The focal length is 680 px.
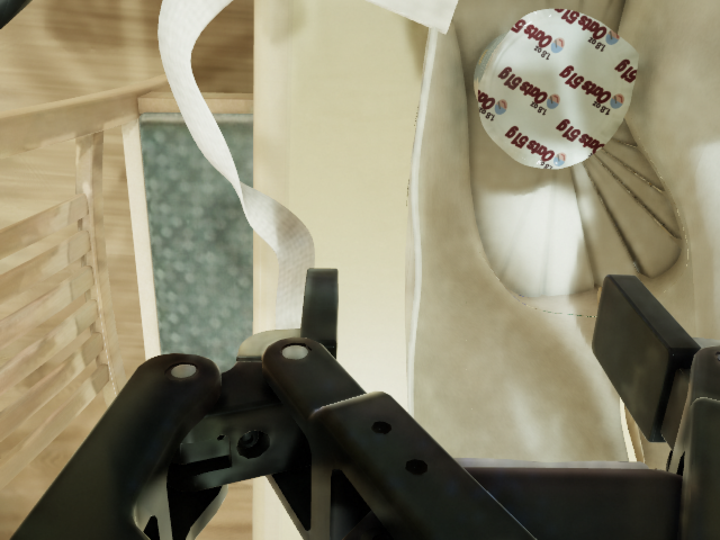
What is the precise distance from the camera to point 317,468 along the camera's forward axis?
10.1 cm

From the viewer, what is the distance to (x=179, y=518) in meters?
0.112

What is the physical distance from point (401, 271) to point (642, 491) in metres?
0.474

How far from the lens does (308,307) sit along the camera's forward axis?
140 millimetres

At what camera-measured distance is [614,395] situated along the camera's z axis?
44.0 centimetres

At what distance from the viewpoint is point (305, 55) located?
0.504m

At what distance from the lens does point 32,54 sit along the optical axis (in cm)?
123.4

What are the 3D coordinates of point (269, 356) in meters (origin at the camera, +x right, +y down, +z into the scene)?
(-0.016, 0.015, 0.117)

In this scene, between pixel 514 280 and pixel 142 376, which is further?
pixel 514 280

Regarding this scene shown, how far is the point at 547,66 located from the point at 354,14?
0.492ft

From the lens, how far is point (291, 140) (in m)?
0.526

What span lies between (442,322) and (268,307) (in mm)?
244

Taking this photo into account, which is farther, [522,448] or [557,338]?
[557,338]

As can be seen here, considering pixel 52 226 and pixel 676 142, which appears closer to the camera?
pixel 676 142

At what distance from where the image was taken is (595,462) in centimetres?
9.9

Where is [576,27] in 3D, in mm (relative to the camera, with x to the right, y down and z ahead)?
(133, -149, 418)

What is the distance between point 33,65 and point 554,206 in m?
1.075
